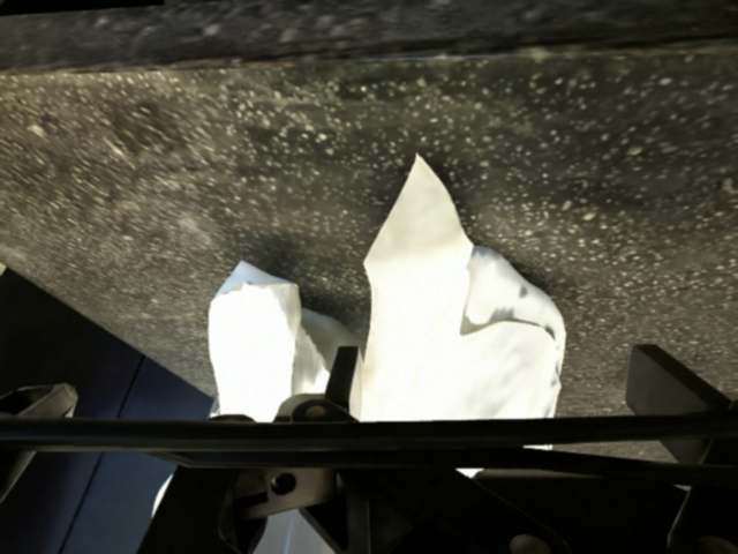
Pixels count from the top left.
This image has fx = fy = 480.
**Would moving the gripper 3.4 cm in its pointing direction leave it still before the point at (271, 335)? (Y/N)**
N

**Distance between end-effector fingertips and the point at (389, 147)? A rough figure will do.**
The distance from the fingertips to the point at (389, 147) is 8 cm.

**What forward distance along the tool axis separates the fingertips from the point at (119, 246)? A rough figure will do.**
In the gripper's forward direction, the gap from the tips to the point at (119, 246) measures 9 cm.

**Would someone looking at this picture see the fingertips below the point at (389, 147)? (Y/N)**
Y.

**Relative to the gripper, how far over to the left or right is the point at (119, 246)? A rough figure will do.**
For the fingers to line up with the point at (119, 246), the hand should shift 18 cm left.

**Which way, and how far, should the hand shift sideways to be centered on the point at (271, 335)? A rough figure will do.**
The left/right gap between the gripper fingers and the point at (271, 335) measures 8 cm left.

